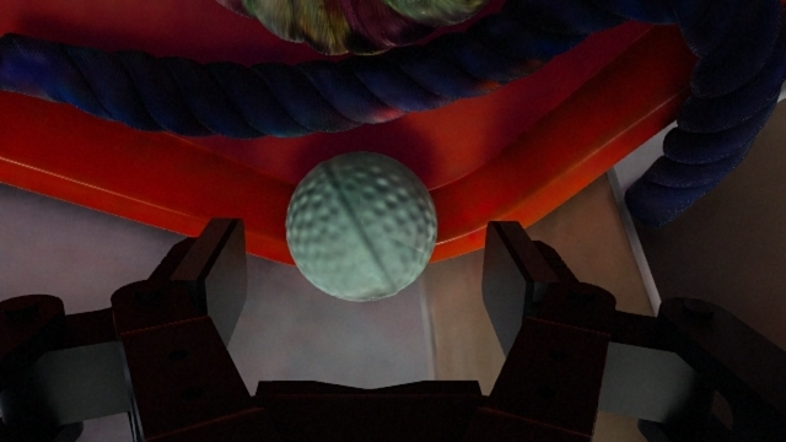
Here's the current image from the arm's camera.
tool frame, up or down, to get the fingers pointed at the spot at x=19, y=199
up
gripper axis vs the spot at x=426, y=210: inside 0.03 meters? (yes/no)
yes
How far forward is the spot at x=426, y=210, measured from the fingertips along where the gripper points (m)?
about 0.007 meters
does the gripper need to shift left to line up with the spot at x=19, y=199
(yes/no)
yes
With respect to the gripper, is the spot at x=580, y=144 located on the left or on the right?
right
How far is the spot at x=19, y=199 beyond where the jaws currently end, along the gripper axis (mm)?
about 11 millimeters
